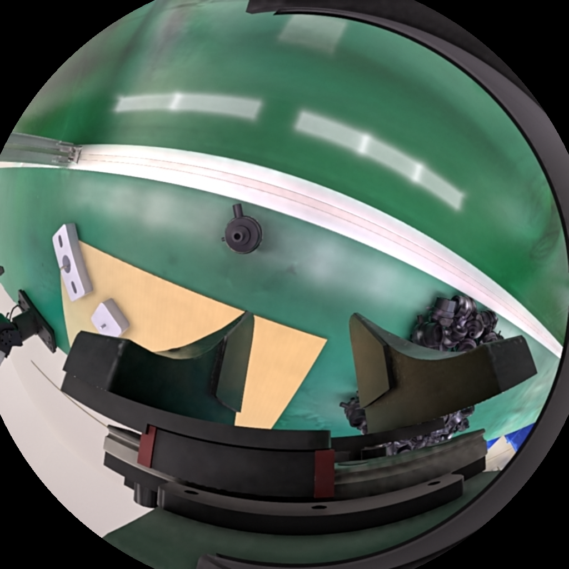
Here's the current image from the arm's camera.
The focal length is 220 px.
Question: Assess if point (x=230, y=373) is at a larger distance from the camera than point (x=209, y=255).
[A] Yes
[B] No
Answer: B

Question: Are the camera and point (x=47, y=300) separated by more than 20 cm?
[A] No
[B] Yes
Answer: B

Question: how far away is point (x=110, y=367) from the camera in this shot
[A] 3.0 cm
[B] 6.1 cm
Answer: A

